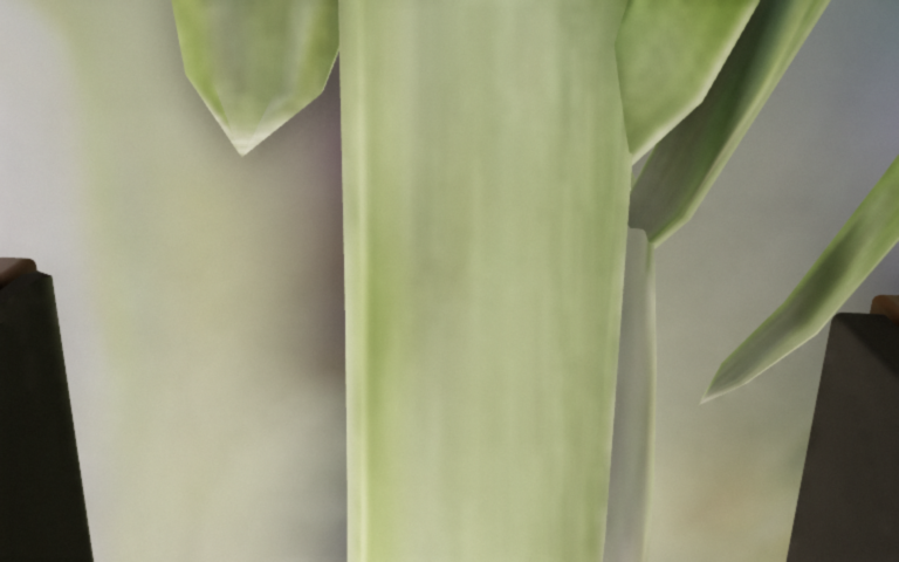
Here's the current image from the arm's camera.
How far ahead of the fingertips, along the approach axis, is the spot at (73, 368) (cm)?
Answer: Approximately 4.2 centimeters.
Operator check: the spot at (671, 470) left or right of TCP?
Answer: Right.
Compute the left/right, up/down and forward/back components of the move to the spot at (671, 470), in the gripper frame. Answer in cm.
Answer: 2.9 centimeters right; 3.4 centimeters down; 5.6 centimeters forward.
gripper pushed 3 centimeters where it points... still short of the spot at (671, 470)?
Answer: Yep.
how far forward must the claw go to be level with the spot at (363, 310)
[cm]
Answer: Approximately 1.4 centimeters.
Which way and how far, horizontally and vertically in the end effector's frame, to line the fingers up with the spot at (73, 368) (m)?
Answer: 0.047 meters left; 0.014 meters down.
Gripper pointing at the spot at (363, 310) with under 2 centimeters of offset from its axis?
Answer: Yep.
